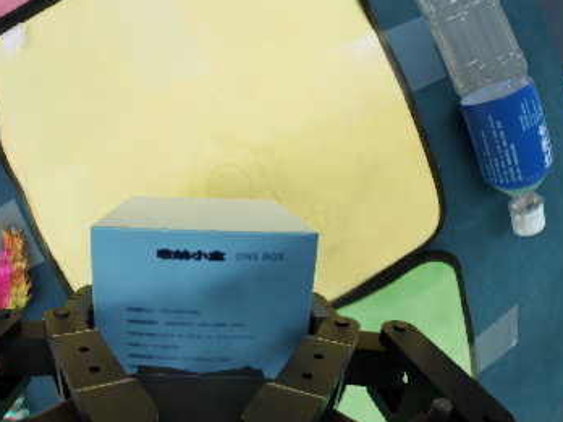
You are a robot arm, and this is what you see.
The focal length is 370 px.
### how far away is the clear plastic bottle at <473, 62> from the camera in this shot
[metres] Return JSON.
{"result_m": 0.220}

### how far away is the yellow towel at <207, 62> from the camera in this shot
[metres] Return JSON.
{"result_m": 0.228}

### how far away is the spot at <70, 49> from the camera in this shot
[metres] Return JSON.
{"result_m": 0.206}

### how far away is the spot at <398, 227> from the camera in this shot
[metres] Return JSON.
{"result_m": 0.274}

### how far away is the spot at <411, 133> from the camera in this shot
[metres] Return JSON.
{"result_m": 0.264}

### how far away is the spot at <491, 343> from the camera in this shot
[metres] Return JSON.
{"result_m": 0.333}

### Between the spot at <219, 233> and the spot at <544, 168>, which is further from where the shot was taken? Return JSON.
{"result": "spot at <544, 168>"}

